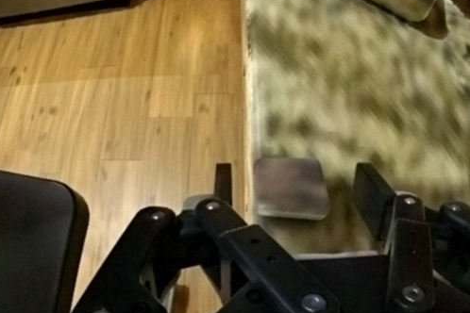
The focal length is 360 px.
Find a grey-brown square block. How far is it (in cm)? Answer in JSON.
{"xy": [272, 188], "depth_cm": 17.0}
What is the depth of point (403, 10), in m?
0.22
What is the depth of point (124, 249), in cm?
10.0
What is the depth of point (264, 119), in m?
0.20
